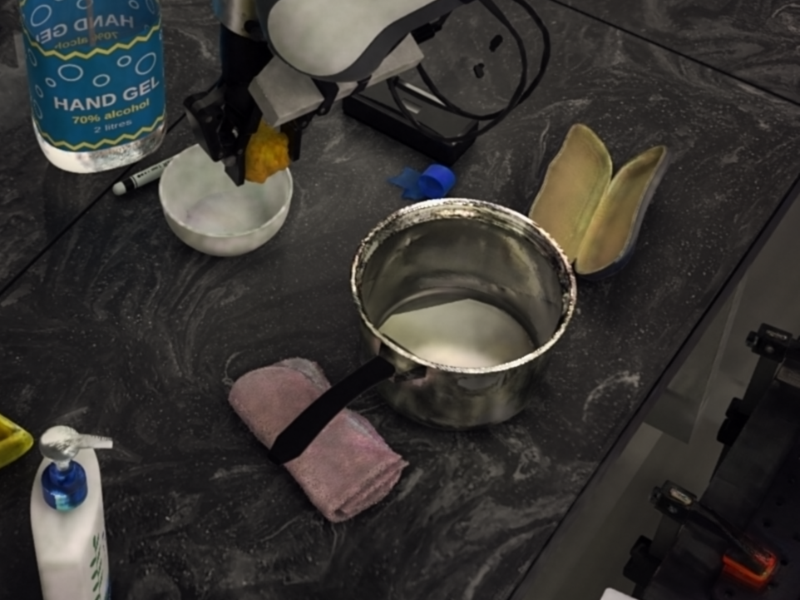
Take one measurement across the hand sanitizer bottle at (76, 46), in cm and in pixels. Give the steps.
Physical size ~ 11.8 cm
Edge pixels: (25, 53), (162, 36)
Apparent size = sqrt((162 - 25)**2 + (53 - 36)**2) = 138 px
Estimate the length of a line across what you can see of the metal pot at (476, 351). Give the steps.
Physical size ~ 15.3 cm
Edge pixels: (360, 322), (533, 398)
Apparent size = sqrt((533 - 360)**2 + (398 - 322)**2) = 189 px
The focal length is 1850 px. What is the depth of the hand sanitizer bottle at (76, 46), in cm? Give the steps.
Distance from the camera = focal length * physical size / apparent size = 1850 * 11.8 / 138 = 158.2 cm
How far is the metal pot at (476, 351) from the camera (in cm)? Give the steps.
Distance from the camera = focal length * physical size / apparent size = 1850 * 15.3 / 189 = 149.8 cm
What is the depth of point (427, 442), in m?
1.479
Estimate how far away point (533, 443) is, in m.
1.478
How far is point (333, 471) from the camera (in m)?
1.430
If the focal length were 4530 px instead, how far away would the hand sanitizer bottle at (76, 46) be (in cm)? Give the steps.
Distance from the camera = focal length * physical size / apparent size = 4530 * 11.8 / 138 = 387.3 cm
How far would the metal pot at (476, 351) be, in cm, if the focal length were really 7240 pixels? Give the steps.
Distance from the camera = focal length * physical size / apparent size = 7240 * 15.3 / 189 = 586.1 cm
